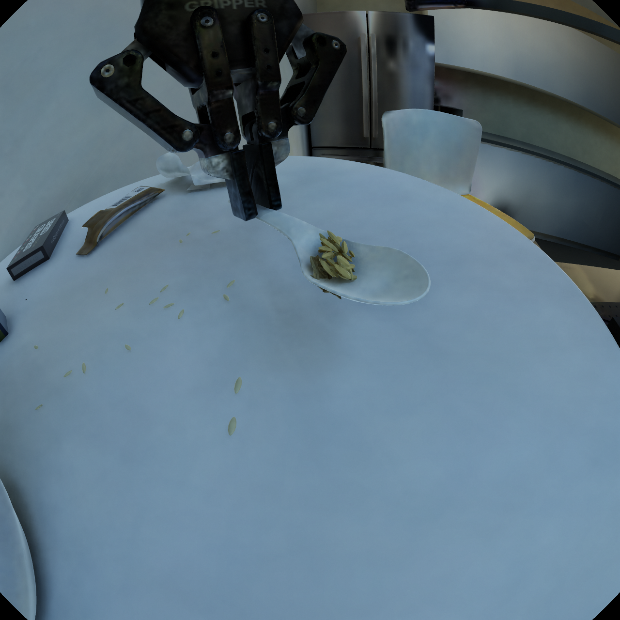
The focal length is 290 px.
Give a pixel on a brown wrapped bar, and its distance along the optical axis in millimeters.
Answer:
(96, 234), 237 millimeters

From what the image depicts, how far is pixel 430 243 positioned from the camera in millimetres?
191

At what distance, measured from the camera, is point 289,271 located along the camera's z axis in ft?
0.574

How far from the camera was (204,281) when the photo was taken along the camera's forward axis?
0.173 meters

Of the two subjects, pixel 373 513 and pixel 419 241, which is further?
pixel 419 241

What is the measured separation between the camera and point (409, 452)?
91 mm

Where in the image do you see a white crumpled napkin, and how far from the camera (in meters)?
(163, 162), 0.328 meters

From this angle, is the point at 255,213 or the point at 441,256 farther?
the point at 441,256

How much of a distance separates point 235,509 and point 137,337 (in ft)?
0.352

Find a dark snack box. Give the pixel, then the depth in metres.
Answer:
[40, 253], 0.228 metres

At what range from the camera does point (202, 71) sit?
8.5 cm

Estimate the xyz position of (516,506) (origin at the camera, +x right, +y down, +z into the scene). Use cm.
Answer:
(7.4, 7.0, 6.7)

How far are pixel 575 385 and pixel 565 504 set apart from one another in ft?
0.202

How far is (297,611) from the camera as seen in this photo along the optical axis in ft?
0.173

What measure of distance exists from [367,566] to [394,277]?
96 mm

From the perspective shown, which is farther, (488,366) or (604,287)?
(604,287)

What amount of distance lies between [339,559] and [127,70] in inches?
7.47

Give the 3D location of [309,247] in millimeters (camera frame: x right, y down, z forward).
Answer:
(0, -25, 113)

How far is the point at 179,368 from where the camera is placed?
0.410ft

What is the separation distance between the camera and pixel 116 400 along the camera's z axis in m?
0.111
